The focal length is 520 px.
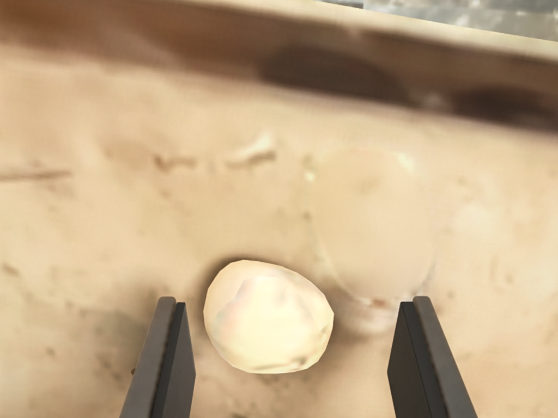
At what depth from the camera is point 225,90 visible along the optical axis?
0.473 ft

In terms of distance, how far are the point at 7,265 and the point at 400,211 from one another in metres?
0.121

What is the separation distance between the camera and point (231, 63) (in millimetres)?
142

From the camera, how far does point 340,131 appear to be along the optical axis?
147 millimetres

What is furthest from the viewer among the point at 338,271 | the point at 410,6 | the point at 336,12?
the point at 410,6

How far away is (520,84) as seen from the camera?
0.472 ft

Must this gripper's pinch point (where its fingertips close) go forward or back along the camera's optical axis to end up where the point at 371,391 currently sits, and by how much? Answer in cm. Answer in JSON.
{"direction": "forward", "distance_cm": 3.6}

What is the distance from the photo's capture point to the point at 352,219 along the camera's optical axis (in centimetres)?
15.4

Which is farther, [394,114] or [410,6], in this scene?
[410,6]

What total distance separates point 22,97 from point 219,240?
69mm

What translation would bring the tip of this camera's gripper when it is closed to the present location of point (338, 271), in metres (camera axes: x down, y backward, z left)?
(-0.014, -0.025, -0.015)

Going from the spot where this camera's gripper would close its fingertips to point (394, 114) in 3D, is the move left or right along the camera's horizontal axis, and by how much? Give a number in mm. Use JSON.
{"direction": "right", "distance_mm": 29}

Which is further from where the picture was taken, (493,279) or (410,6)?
(410,6)

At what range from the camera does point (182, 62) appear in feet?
0.466

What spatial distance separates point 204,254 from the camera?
0.516ft

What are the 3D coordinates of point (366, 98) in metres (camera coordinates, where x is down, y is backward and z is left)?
(-0.031, -0.145, -0.025)

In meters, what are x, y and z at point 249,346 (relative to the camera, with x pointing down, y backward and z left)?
(0.036, -0.135, 0.008)

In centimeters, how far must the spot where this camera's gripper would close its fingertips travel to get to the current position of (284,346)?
0.4

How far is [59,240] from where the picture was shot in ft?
0.511

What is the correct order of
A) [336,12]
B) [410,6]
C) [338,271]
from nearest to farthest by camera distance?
[336,12] < [338,271] < [410,6]

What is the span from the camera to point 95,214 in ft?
0.504

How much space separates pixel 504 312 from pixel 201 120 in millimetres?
111

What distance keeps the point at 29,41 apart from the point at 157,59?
3.5 cm

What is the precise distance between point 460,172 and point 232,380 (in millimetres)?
97

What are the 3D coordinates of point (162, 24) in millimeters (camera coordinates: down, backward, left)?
(-50, -139, 31)

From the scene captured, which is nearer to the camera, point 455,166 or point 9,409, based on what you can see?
point 455,166
